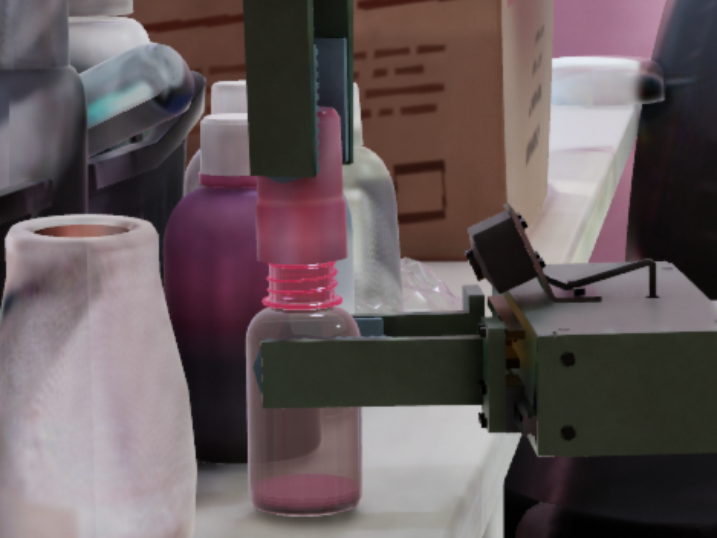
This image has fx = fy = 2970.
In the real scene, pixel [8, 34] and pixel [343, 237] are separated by 0.149 m, point to point.
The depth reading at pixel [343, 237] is 1.073 m.
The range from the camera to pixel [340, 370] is 1.058 m.
